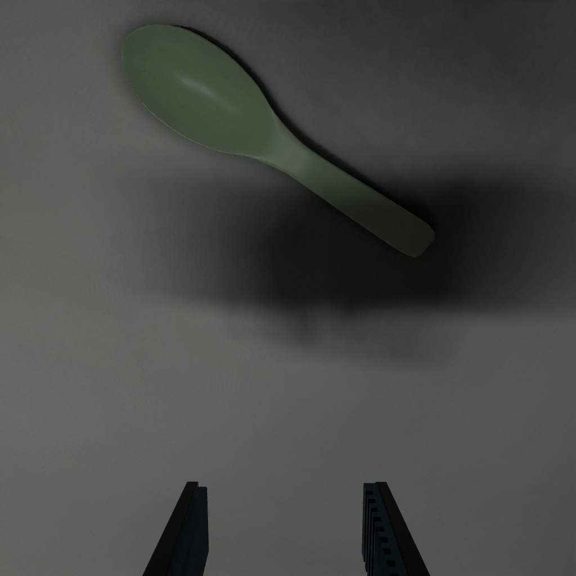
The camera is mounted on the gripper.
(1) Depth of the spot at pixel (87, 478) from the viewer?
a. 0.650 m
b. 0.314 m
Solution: b.
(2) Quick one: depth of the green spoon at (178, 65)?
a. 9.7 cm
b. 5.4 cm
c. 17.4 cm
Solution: c.
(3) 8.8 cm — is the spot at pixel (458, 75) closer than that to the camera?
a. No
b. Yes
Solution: a.
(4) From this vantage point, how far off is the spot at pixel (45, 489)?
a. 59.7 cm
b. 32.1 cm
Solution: b.
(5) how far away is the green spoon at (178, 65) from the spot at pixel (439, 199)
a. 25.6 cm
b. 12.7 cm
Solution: b.
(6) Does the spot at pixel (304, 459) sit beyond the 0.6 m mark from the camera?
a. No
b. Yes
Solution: a.
